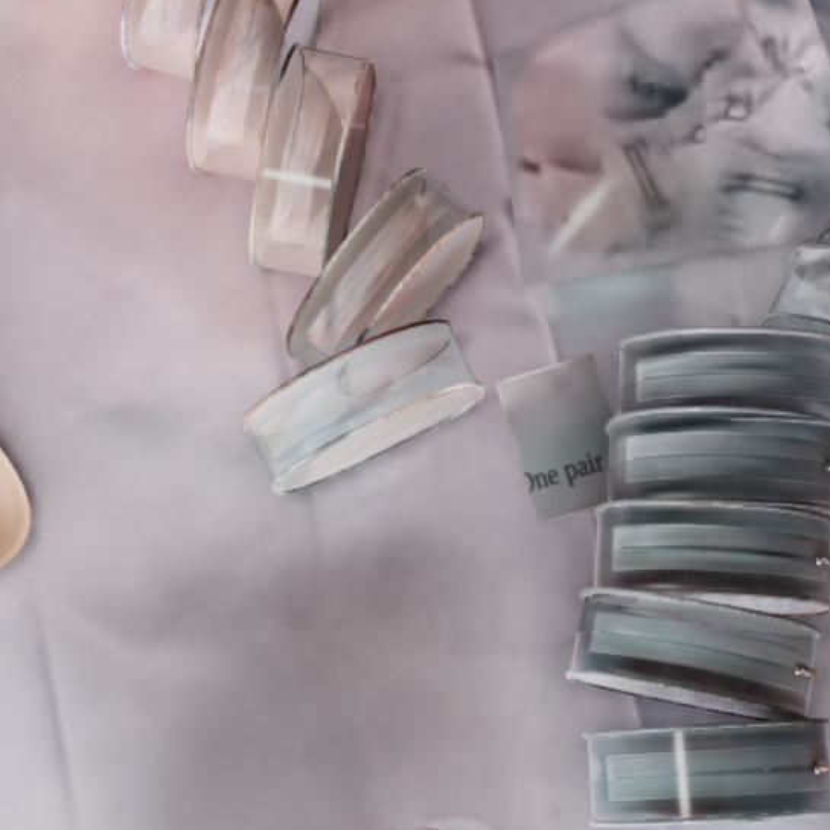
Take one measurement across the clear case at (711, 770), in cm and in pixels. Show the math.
Real size ≈ 6.2 cm
Endpoints: (709, 723), (714, 823)
Size in pixels = √((714 − 709)² + (823 − 723)²) = 100 px
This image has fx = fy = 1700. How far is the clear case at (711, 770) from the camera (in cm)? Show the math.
Depth = focal length × real size / size in pixels = 1700 × 6.2 / 100 = 105.4 cm
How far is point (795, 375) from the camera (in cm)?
112.3
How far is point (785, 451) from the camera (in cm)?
111.3
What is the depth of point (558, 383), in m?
1.236
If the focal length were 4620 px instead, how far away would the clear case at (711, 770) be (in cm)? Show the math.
Depth = focal length × real size / size in pixels = 4620 × 6.2 / 100 = 286.4 cm
